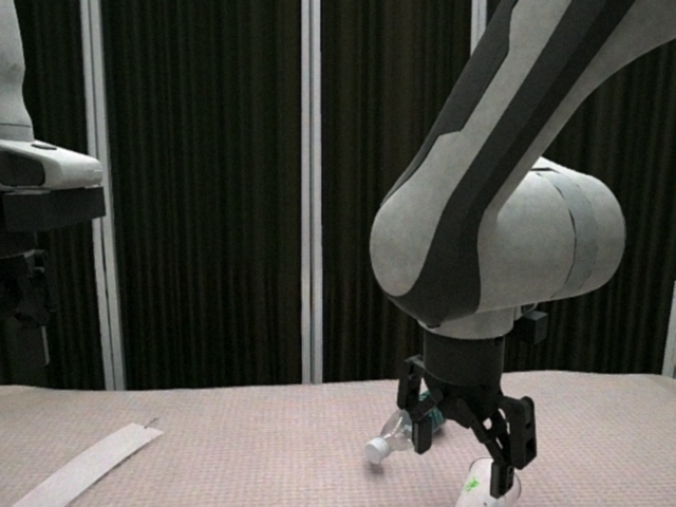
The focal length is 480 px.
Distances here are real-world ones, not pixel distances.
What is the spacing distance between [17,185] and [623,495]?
0.774 meters

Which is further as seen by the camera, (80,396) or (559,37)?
(80,396)

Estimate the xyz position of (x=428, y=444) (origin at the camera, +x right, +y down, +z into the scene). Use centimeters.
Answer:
(9.9, 20.9, 52.5)

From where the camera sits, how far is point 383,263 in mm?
308

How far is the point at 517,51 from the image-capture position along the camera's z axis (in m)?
0.222

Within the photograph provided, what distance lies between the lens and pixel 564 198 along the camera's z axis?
312 millimetres

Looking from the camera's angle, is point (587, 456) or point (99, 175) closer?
point (99, 175)

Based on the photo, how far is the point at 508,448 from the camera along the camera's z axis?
444mm

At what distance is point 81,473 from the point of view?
0.676 m

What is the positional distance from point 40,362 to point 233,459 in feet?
1.219

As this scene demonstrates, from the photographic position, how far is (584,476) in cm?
67.9

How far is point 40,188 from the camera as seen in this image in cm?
32.8

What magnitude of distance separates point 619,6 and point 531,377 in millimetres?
914

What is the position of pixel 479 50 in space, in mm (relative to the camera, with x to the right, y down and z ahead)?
(73, -105, 248)

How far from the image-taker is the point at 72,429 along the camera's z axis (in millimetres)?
795

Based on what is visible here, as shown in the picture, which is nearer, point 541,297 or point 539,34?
point 539,34

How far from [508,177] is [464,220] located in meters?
0.031
